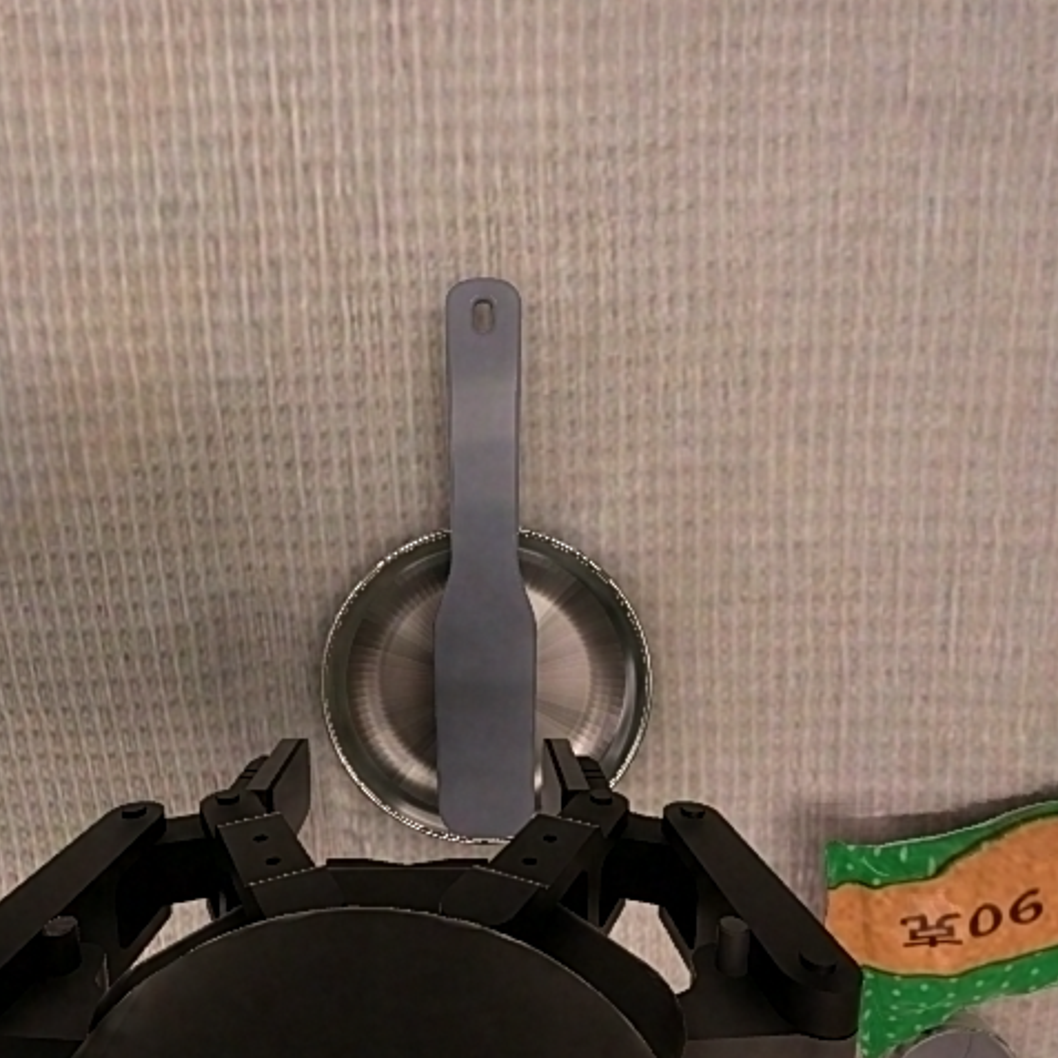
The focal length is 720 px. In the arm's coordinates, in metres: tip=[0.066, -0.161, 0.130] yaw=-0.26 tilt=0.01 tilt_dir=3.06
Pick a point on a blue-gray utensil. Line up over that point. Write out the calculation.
Blue-gray utensil: at (482, 786)
Spot straight below the gripper: (437, 693)
Error right in the image ≈ 0.017 m
Error up in the image ≈ -0.037 m
Image right, in the arm's axes = (cos(yaw), sin(yaw)) = (cos(-0.26), sin(-0.26)) = (0.966, -0.257)
Image up, in the arm's axes = (-sin(yaw), cos(yaw)) = (0.257, 0.966)
Move = error right · image right + error up · image up = 0.017 · (0.966, -0.257) + (-0.037) · (0.257, 0.966) = (0.007, -0.040) m
Target = tip + move = (0.066, -0.161) + (0.007, -0.040) = (0.073, -0.201) m
Length of the move = √(0.007² + (-0.040)²) = 0.041 m
Already lined up (within 0.02 m)? 0.041 ≥ 0.02, so no
